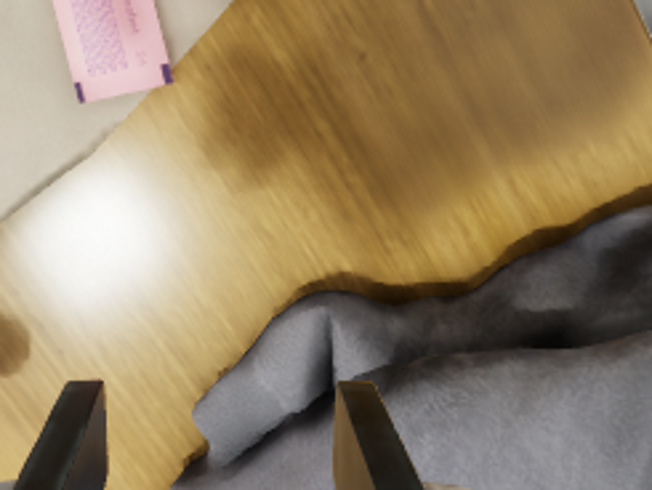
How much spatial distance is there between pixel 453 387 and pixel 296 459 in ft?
0.198

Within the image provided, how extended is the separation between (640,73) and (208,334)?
0.607 feet

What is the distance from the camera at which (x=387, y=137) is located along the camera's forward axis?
22.7cm

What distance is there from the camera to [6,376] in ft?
0.763

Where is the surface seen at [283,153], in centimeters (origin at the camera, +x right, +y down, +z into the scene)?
(-1.7, -3.4, 22.3)

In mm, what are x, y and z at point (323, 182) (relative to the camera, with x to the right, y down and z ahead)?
(-2, -24, 228)

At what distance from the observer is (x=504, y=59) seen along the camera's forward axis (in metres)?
0.225

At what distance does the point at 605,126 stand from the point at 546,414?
0.110 m

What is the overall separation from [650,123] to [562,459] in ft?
0.414

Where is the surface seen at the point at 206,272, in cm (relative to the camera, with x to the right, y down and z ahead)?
(-4.8, 1.1, 23.2)

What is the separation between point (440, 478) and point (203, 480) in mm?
93

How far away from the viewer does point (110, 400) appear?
24.2cm

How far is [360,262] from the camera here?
0.786 feet

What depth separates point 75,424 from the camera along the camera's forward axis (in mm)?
96

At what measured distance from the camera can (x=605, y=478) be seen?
0.194 metres

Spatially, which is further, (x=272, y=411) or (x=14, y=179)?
(x=272, y=411)

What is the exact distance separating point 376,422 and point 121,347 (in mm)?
159

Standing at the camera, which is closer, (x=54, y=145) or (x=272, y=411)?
(x=54, y=145)

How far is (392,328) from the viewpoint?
0.223 m

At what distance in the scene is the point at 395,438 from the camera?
0.103m
